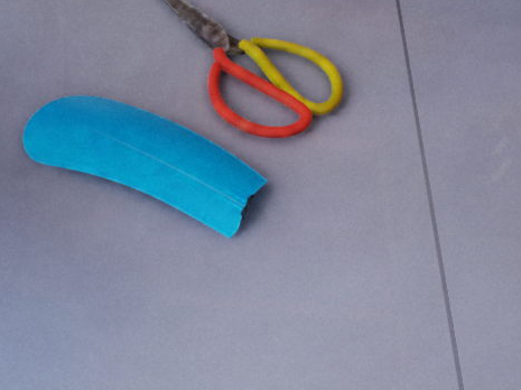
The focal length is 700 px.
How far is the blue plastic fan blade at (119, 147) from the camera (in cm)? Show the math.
True span ≈ 16.3 cm
Opposite edges: (34, 113), (251, 200)
Span in pixels = √((251 − 34)² + (200 − 113)²) = 234 px
Depth = focal length × true span ÷ span in pixels = 700 × 16.3 ÷ 234 = 48.8 cm
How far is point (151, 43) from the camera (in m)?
0.560
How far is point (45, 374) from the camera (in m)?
0.384
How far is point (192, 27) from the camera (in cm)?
57.1
